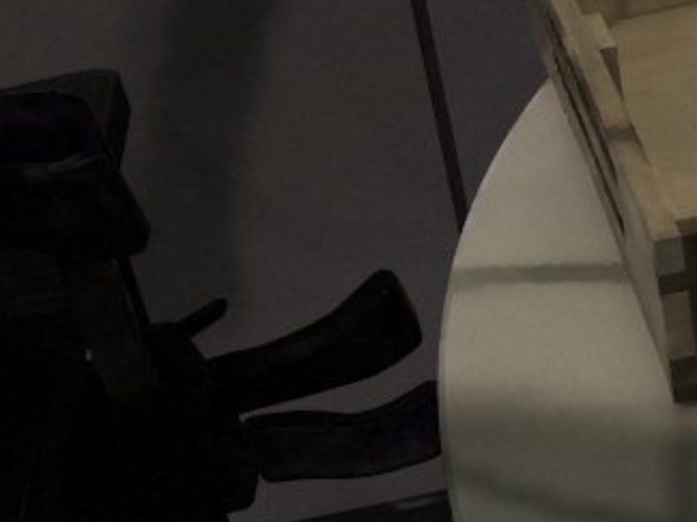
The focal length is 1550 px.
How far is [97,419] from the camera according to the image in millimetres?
490

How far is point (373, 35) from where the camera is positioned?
1.369 meters

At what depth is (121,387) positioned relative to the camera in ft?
1.587

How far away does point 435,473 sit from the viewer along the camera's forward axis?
1594 mm

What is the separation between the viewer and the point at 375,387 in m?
1.540

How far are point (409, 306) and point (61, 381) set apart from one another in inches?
4.69

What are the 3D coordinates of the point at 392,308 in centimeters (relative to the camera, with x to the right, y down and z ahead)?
(1.4, 1.5, 49.9)

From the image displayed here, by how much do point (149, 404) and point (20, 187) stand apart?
0.267ft

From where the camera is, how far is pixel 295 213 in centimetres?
144.6

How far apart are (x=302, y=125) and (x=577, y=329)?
96.0 centimetres

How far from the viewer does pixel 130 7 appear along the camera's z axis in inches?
53.09

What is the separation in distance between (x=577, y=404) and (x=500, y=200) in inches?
5.19

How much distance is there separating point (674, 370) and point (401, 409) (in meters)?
0.134

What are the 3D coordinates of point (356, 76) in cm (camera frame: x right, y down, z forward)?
(0.7, -16.2, 138.6)

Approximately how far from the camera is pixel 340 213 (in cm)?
144.8

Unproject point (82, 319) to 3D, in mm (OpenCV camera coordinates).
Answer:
(-80, 18, 473)

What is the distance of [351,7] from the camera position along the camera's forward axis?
135.7 cm
